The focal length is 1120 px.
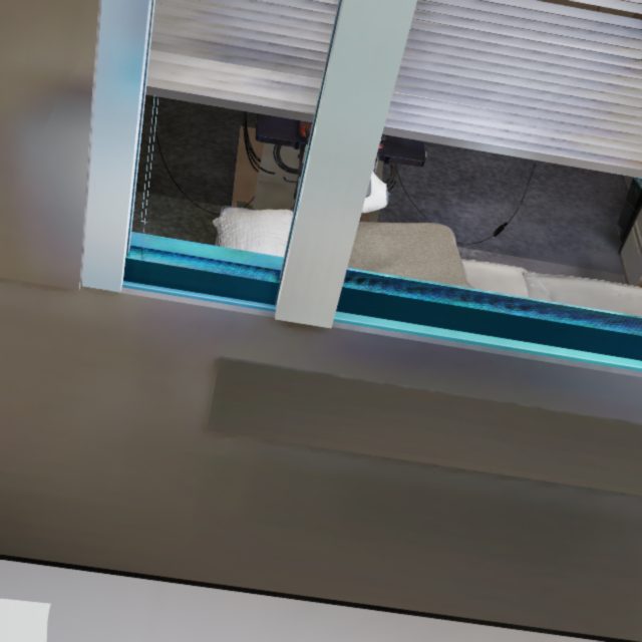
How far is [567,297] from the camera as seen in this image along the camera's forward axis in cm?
405.8

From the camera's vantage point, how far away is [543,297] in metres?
4.046

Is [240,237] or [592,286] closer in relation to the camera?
[240,237]

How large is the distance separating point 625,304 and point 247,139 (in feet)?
5.028

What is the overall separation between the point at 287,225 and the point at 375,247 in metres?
0.340

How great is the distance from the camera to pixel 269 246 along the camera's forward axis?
3.540m

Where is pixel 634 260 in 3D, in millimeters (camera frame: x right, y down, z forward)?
(1359, -263, 4876)

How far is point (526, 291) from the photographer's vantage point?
4069 millimetres

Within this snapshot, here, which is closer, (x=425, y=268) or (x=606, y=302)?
(x=425, y=268)

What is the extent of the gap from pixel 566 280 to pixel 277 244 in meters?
1.204

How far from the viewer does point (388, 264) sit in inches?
147.42

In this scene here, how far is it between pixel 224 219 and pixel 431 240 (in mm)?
726

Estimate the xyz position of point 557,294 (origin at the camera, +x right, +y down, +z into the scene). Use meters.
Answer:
(0.854, -0.096, 4.063)

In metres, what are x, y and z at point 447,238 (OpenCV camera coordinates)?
(0.441, -0.287, 3.907)

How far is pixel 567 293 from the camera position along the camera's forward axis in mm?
4075

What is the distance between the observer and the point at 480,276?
4.054 m

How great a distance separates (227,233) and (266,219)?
135mm

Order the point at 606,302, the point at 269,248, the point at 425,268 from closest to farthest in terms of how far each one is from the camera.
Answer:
the point at 269,248 < the point at 425,268 < the point at 606,302

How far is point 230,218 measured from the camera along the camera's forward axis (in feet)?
12.100

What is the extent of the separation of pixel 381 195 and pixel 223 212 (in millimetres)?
607

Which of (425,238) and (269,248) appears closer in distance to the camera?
(269,248)

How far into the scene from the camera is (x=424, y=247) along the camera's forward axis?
3844 mm

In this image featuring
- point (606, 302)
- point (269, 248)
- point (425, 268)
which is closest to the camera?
point (269, 248)
